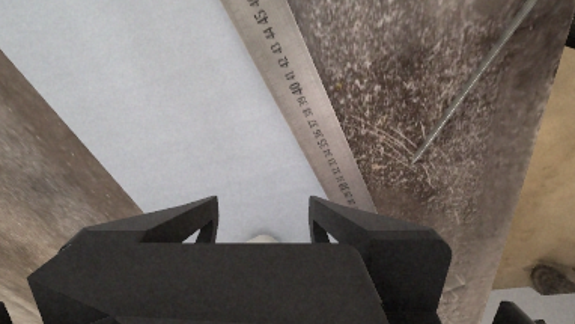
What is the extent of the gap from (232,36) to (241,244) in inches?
5.93

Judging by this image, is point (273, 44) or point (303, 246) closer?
point (303, 246)

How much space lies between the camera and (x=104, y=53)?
0.586 feet

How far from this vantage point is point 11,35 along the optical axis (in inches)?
6.71

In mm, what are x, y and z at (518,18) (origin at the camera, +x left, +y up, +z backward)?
(-133, 83, -169)

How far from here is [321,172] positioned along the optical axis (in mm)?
237

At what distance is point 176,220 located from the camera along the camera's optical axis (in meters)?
0.084

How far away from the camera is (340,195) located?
0.253 meters

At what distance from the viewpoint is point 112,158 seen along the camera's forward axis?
9.09 inches

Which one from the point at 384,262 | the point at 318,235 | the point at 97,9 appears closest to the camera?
the point at 384,262

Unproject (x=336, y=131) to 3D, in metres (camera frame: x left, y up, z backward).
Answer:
(-0.036, 0.023, -0.214)

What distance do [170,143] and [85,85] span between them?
7.2 centimetres

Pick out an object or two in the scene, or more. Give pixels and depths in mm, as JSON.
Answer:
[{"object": "thin grey metal rod", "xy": [489, 58], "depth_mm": 182}]

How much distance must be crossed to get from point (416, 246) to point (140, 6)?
0.191m

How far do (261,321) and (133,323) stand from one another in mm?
22

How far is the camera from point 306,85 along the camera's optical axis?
0.191 metres

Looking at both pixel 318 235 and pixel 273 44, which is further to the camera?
pixel 273 44

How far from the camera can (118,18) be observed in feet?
0.545
